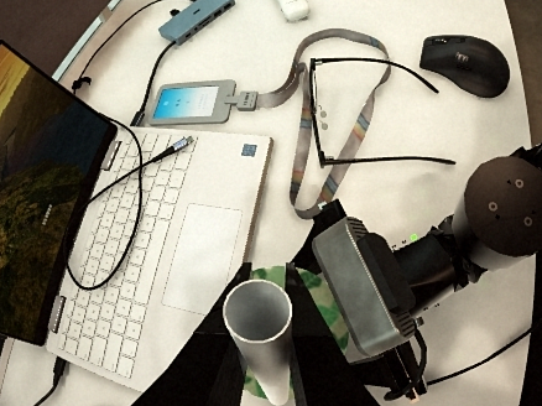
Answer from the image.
tool tip to the silver laptop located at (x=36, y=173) (mm)	368
